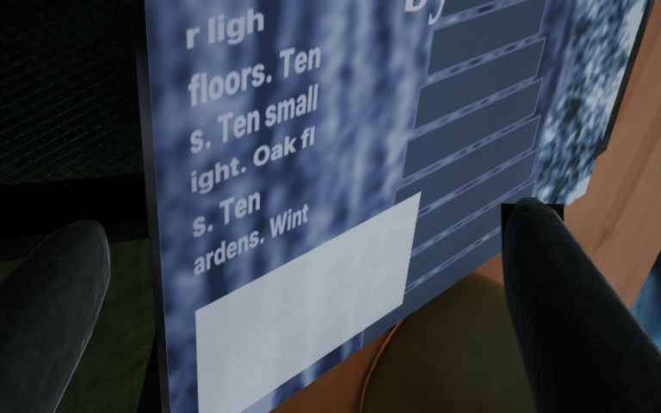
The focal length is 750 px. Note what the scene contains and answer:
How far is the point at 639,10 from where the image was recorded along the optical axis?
0.907 ft

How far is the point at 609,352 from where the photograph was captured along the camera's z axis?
0.074 meters

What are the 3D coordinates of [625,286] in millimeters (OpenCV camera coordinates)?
(215, 58, 546)

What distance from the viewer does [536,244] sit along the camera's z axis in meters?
0.091

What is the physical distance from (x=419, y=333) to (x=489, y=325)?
0.084 feet

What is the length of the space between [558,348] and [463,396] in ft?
0.628

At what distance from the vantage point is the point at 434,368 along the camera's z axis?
0.884ft

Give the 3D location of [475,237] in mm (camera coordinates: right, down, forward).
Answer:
(51, 11, 262)

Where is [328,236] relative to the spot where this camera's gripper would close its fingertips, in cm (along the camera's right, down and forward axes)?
(0.2, 0.4, 9.7)

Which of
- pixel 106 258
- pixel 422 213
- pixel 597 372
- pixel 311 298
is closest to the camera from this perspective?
pixel 597 372

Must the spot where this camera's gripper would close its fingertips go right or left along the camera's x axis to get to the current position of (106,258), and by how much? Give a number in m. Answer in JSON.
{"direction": "left", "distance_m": 0.025}

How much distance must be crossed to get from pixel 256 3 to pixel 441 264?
0.136 m

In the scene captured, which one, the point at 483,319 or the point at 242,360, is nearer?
the point at 242,360

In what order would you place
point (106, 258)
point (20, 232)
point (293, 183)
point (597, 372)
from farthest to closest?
point (20, 232), point (293, 183), point (106, 258), point (597, 372)

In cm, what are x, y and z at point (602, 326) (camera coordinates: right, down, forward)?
(2.8, 1.2, 7.8)

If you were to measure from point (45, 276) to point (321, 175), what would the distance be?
101 millimetres

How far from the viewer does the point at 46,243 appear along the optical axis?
8.8 cm

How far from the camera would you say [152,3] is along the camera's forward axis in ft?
0.401

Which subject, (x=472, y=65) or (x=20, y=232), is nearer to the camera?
(x=472, y=65)

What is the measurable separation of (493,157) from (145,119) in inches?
5.45

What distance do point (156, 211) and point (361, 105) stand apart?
0.190 ft

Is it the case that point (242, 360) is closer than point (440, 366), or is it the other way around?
point (242, 360)

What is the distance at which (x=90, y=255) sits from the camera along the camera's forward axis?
8.9 centimetres

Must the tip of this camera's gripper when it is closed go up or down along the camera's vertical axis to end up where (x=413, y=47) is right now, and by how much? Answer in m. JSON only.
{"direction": "up", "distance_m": 0.042}

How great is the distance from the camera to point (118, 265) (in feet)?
2.672

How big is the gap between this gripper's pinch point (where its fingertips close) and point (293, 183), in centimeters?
7.7

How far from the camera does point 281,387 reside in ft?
0.692
